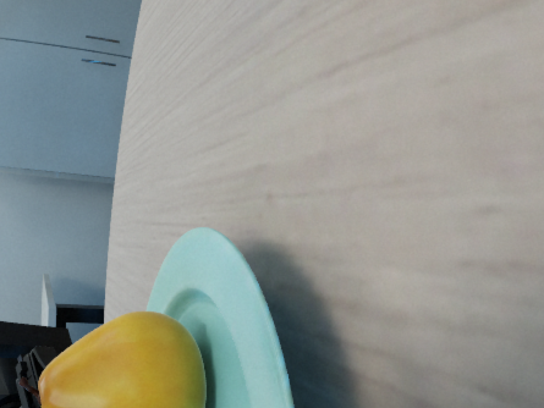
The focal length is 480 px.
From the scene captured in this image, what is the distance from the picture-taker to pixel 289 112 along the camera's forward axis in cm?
24.9

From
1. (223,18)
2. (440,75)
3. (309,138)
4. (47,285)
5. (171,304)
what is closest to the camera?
(440,75)

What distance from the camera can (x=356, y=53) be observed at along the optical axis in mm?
202

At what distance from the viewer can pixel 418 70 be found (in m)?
0.167

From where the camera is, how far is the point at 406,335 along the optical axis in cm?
15.8

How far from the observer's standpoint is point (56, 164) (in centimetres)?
172.7

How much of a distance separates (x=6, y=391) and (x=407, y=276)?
0.416 metres

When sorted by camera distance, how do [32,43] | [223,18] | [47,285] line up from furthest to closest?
[47,285] > [32,43] > [223,18]

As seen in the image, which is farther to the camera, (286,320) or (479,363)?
(286,320)

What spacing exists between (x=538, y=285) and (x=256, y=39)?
0.774ft

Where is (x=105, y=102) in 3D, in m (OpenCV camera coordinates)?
(-0.656, -0.410, 1.813)

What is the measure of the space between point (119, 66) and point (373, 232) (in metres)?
1.867

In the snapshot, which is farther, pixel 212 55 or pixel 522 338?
pixel 212 55

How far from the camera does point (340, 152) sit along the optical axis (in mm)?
205

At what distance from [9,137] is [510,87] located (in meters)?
1.857

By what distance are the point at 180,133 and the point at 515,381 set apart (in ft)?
1.167

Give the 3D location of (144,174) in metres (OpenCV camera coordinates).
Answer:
(-0.142, -0.034, 0.527)

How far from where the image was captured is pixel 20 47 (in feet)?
5.385

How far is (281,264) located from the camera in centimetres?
23.9

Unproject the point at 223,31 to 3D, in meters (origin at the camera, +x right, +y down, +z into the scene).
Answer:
(-0.037, -0.133, 0.354)

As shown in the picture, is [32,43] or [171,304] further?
[32,43]

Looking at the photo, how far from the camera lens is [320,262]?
0.209 metres

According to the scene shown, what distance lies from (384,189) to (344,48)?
0.074m
